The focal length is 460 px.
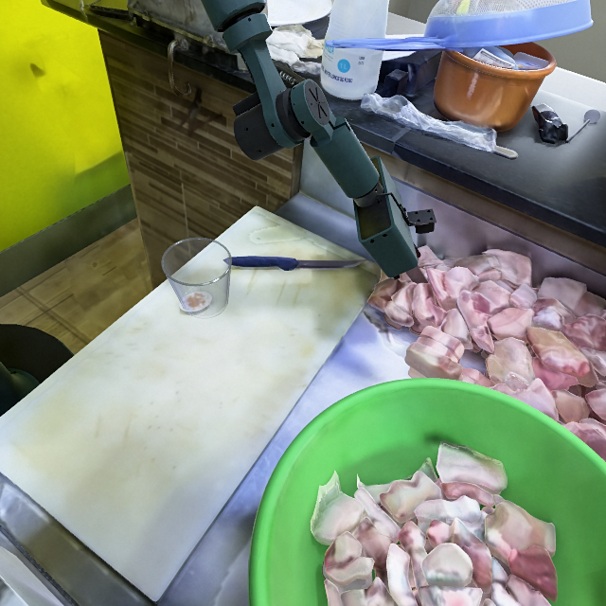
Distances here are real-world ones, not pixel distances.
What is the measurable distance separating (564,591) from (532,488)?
0.290ft

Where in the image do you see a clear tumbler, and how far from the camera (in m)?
(211, 259), 0.628 m

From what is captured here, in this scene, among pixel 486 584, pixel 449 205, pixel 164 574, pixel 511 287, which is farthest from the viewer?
pixel 449 205

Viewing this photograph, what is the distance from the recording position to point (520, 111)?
0.61m

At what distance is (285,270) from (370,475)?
1.083ft

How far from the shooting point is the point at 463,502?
0.45 metres

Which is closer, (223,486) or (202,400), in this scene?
(223,486)

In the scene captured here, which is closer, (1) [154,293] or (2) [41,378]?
(1) [154,293]

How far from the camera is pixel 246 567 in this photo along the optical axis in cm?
44.5

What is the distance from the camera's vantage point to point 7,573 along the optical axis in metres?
0.23

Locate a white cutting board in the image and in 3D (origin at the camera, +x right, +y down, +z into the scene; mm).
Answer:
(164,469), at (-147, 176, 487)

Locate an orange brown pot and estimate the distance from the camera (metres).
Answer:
(477, 98), 0.595 metres

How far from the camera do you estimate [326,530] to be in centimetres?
43.0

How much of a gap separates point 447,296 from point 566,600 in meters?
0.34

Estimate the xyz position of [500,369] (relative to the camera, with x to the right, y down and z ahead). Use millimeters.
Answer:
(241, 82, 562)

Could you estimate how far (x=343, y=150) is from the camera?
50.3 cm

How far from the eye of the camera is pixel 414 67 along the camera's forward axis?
674 mm

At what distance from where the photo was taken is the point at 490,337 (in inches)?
22.15

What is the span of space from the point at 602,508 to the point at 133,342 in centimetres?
52.6

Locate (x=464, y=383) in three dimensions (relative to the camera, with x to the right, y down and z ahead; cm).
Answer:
(15.5, 7.7, 44.1)
